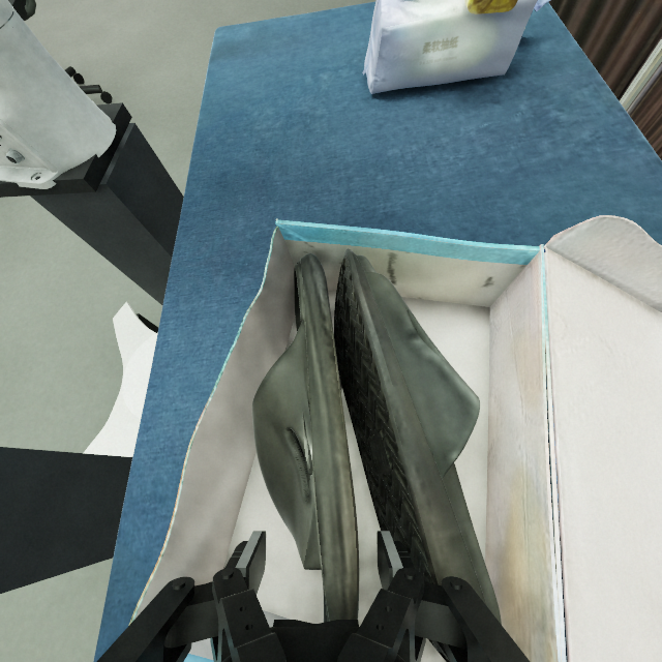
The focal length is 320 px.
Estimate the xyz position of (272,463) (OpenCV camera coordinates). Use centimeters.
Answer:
(-3.7, 8.4, 20.2)

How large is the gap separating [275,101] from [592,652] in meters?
0.652

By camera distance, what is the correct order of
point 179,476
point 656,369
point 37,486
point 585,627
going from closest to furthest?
1. point 585,627
2. point 656,369
3. point 179,476
4. point 37,486

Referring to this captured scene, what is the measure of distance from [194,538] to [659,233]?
503 millimetres

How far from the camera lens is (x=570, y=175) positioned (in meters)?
0.375

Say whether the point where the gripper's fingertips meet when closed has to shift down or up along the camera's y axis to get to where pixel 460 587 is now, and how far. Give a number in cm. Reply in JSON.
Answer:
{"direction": "up", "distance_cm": 1.9}

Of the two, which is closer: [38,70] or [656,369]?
[656,369]

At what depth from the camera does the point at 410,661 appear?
0.369 ft

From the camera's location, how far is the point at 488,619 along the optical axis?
0.115 meters

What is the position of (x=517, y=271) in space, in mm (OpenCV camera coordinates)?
(147, -47, 249)

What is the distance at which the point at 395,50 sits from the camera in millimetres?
416

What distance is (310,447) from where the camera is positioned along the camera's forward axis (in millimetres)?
178

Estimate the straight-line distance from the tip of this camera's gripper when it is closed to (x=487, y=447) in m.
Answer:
0.159

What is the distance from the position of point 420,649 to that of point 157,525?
9.16 inches

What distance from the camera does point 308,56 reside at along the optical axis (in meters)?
0.544

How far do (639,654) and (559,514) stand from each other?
2.79 inches

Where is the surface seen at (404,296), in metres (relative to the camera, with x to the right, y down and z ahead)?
(0.076, -0.035, 0.324)

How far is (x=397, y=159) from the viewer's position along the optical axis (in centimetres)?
41.7

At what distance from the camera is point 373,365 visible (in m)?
0.199

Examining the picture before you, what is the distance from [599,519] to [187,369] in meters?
0.334

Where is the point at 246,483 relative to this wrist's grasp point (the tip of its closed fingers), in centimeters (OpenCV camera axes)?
(-6.6, 0.4, 8.6)

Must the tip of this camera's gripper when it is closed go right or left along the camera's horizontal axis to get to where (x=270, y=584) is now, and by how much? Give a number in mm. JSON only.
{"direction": "left", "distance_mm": 40}

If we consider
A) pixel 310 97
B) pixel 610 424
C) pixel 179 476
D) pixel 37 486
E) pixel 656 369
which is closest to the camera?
pixel 610 424

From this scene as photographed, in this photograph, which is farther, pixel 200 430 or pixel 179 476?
pixel 179 476

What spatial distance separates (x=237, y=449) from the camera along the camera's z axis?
0.243 metres

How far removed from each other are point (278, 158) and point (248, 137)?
0.073 m

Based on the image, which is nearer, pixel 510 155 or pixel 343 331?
pixel 343 331
